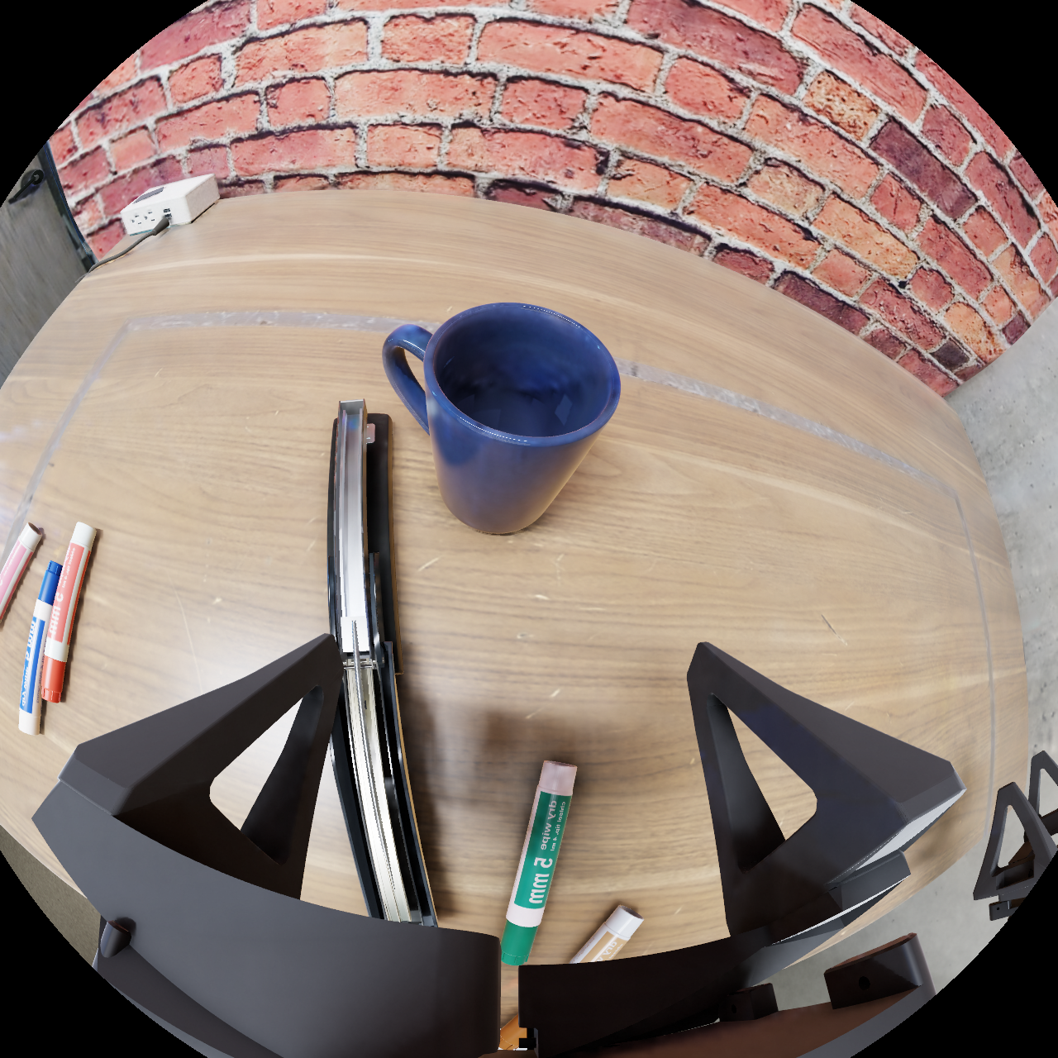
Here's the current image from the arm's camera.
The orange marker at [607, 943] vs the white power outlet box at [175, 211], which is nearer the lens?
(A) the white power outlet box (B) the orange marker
B
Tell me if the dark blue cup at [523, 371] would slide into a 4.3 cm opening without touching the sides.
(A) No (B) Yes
A
